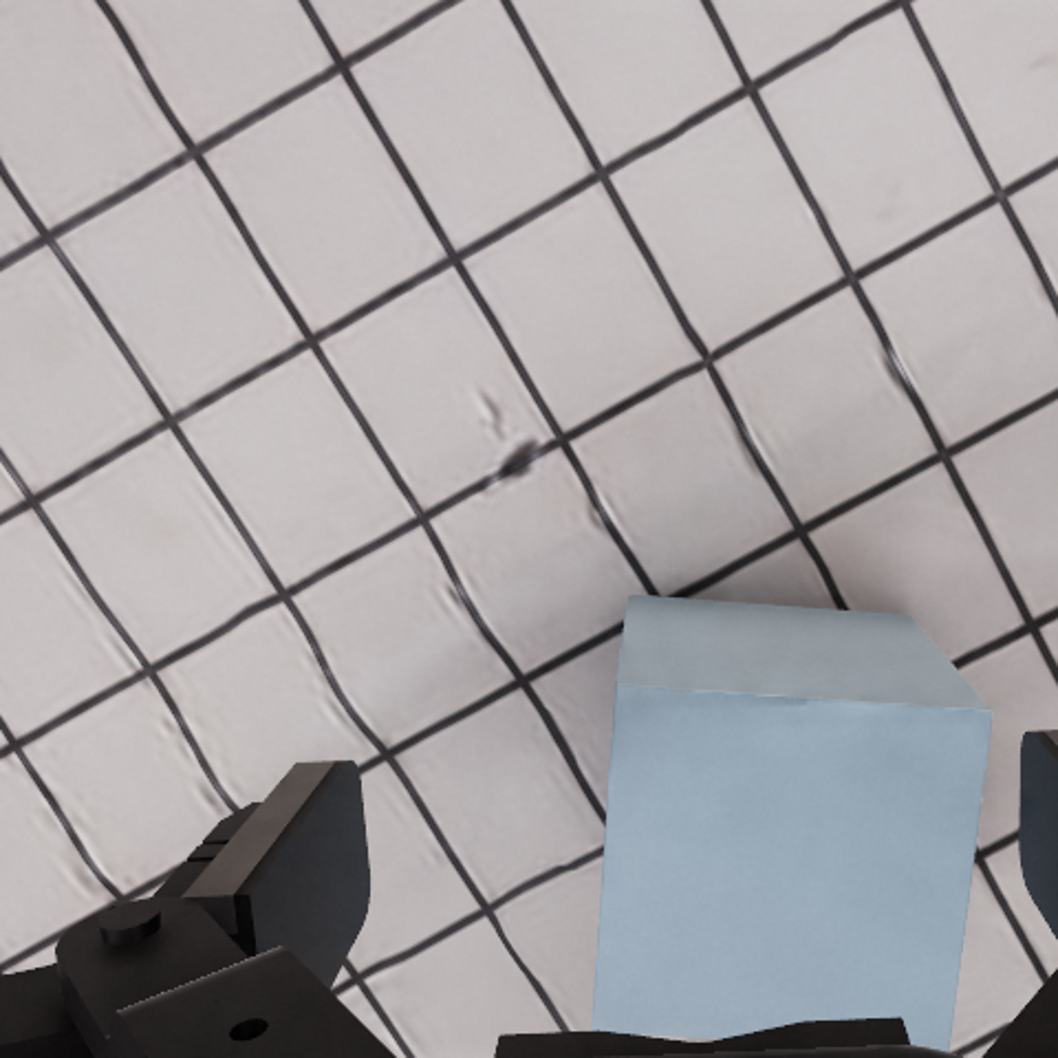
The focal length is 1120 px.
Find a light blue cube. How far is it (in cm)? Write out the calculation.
Pixel: (827, 862)
Edges: (606, 812), (976, 839)
Size in the image = √((976 - 606)² + (839 - 812)²) = 371 px
Physical size ≈ 6.9 cm
Depth = focal length · physical size / size in the image = 1120 · 6.9 / 371 = 20.8 cm
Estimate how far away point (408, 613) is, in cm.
26.9
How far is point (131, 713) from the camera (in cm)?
27.4
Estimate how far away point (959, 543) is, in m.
0.270
